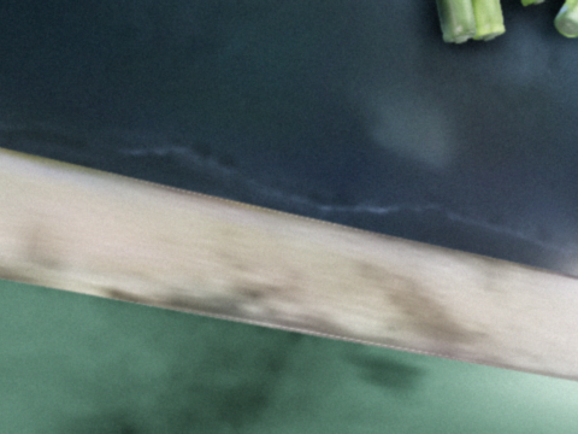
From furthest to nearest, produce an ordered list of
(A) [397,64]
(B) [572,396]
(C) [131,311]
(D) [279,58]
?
(B) [572,396] > (A) [397,64] > (D) [279,58] > (C) [131,311]

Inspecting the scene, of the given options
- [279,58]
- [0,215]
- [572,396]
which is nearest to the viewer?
[0,215]

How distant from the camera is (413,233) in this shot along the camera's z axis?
0.37 m

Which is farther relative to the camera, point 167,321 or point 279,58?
point 279,58

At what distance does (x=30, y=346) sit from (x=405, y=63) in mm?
192

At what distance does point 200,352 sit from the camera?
0.33 m

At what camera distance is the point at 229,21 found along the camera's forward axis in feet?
1.11

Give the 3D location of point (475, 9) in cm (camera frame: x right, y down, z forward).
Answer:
(8.0, -8.9, 38.2)

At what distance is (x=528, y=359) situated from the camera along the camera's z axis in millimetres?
390

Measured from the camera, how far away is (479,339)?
1.245 ft

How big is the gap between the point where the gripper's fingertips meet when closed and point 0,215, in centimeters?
10.5

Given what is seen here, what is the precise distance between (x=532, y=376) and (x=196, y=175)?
0.595ft

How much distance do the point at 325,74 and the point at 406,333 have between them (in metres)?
0.11

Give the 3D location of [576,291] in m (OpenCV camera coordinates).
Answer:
(0.131, 0.034, 0.406)

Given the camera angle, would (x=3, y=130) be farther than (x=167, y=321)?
No

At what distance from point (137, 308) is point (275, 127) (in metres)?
0.09

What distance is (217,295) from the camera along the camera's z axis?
32.7 centimetres

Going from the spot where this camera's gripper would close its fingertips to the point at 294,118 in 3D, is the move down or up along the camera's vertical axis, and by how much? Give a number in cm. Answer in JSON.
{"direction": "up", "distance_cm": 5.1}

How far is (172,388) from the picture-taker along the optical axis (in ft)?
1.05

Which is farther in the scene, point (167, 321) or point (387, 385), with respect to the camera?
point (387, 385)

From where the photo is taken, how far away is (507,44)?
15.80 inches

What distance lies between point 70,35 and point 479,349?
211mm

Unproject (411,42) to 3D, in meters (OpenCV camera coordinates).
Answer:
(0.052, -0.074, 0.378)

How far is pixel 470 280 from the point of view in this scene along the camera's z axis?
14.95 inches

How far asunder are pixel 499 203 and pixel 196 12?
158 millimetres

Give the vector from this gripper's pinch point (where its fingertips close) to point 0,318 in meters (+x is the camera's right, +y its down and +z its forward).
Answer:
(-0.006, 0.022, 0.106)
